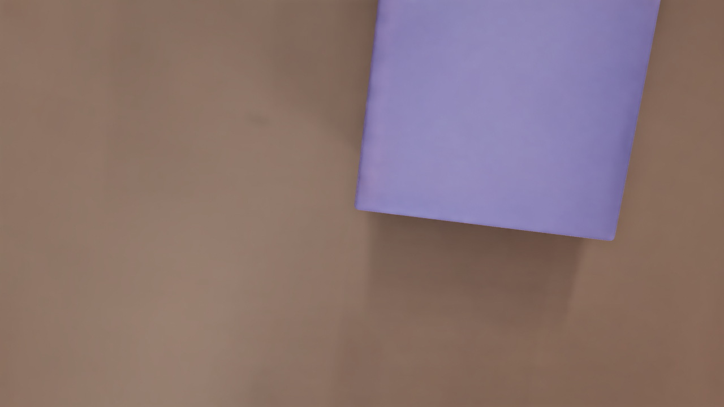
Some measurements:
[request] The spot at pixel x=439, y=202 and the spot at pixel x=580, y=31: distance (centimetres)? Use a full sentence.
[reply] From the spot at pixel x=439, y=202 to the spot at pixel x=580, y=31 it is 4.8 centimetres.
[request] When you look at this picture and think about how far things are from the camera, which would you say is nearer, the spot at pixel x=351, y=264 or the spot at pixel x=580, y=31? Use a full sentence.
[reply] For the spot at pixel x=351, y=264 versus the spot at pixel x=580, y=31, closer to the camera is the spot at pixel x=580, y=31.
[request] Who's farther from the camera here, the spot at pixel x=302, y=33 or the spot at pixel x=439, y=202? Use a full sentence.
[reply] Between the spot at pixel x=302, y=33 and the spot at pixel x=439, y=202, the more distant from the lens is the spot at pixel x=302, y=33.
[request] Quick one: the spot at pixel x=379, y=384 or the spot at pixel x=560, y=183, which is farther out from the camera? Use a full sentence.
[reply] Given the spot at pixel x=560, y=183 and the spot at pixel x=379, y=384, the farther one from the lens is the spot at pixel x=379, y=384.
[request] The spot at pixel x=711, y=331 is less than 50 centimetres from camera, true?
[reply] Yes
